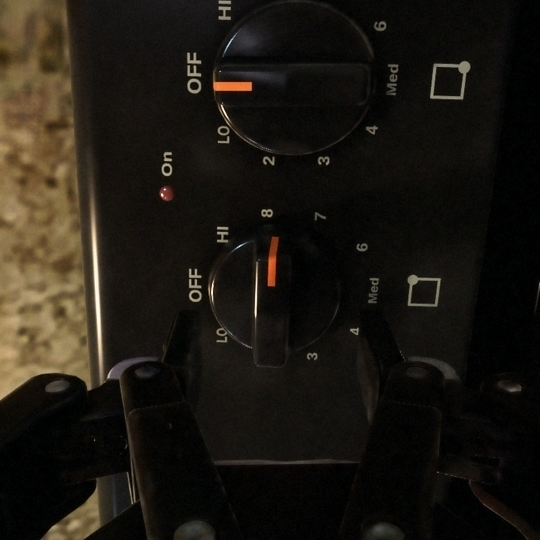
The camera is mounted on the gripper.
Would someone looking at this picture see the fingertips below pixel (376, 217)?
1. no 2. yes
2.
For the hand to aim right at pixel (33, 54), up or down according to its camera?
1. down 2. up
2.
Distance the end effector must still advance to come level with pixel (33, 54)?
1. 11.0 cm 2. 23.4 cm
1.
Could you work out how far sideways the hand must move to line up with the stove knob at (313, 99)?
Right by 1.0 cm
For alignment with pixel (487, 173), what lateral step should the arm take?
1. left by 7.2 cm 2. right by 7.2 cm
2.
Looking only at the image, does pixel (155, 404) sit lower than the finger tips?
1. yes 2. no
1.
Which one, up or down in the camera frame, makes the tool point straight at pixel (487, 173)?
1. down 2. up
2.
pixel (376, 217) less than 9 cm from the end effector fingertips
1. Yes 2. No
1.
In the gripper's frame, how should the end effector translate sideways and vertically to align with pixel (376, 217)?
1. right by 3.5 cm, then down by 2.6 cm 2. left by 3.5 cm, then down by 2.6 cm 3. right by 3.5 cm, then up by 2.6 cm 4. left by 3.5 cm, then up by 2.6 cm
3.
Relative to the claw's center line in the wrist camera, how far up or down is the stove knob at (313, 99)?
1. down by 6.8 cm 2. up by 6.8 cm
2.
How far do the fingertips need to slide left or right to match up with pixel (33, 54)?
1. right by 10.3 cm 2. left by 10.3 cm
2.
